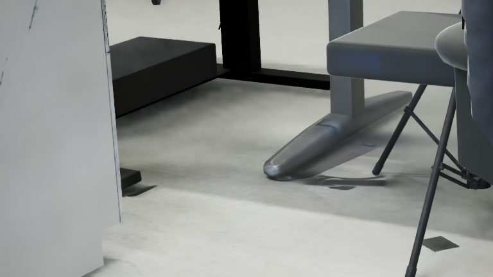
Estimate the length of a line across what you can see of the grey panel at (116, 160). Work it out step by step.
Actual span ~ 29.9 cm
Opposite edges: (107, 52), (122, 222)
Span in the image = sqrt((122 - 107)**2 + (222 - 52)**2) = 171 px
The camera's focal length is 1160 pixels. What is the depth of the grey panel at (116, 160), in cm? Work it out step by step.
Depth = focal length * actual span / span in the image = 1160 * 29.9 / 171 = 202.8 cm
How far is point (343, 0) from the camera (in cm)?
255.9
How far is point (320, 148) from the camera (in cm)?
252.4
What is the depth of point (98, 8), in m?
1.90
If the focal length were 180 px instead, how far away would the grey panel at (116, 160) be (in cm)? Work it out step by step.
Depth = focal length * actual span / span in the image = 180 * 29.9 / 171 = 31.5 cm
